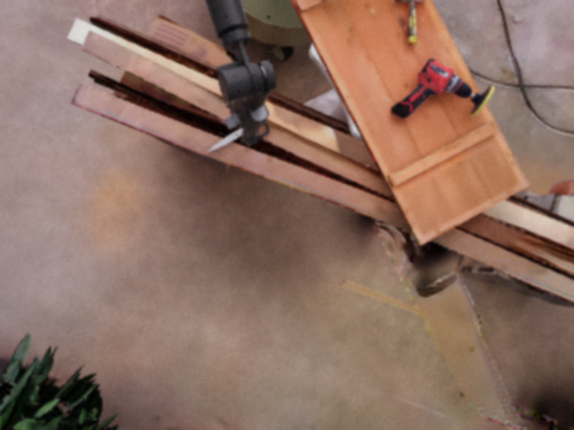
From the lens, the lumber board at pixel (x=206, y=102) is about 1.3 metres away.
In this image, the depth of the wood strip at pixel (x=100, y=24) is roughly 1.4 metres.
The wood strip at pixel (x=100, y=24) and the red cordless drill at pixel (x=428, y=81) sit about 1.0 metres from each other.
